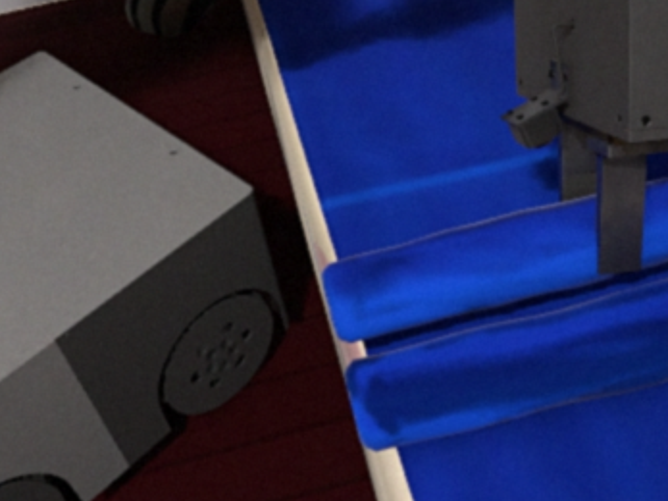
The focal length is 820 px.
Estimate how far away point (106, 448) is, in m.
0.99
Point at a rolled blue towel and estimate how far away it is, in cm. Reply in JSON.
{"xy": [470, 278], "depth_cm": 45.9}
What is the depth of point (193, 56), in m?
1.82
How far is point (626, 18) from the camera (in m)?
0.39
